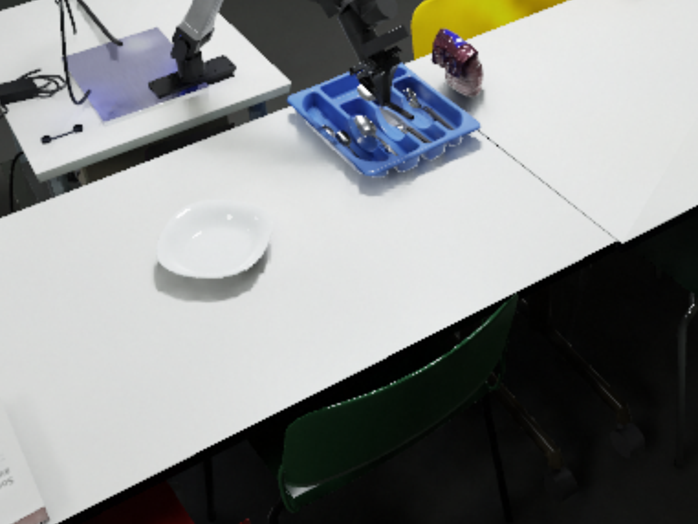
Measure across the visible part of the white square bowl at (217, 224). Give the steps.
Real size: about 21.1 cm
Opposite edges: (157, 239), (269, 239)
Size in pixels = 269 - 157 = 112 px
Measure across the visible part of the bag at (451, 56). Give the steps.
Real size: about 14.8 cm
Opposite edges: (434, 39), (481, 86)
Size in pixels = sqrt((481 - 434)^2 + (86 - 39)^2) = 66 px
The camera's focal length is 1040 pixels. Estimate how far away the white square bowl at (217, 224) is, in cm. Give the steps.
Distance = focal length * real size / size in pixels = 1040 * 21.1 / 112 = 195.9 cm
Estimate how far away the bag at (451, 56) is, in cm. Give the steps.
Distance = focal length * real size / size in pixels = 1040 * 14.8 / 66 = 233.2 cm
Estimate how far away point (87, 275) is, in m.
1.936
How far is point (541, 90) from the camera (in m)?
2.309
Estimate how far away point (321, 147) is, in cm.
220.5
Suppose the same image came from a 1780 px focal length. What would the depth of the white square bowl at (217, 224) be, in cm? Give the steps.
Distance = focal length * real size / size in pixels = 1780 * 21.1 / 112 = 335.3 cm
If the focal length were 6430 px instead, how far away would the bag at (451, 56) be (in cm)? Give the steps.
Distance = focal length * real size / size in pixels = 6430 * 14.8 / 66 = 1441.9 cm
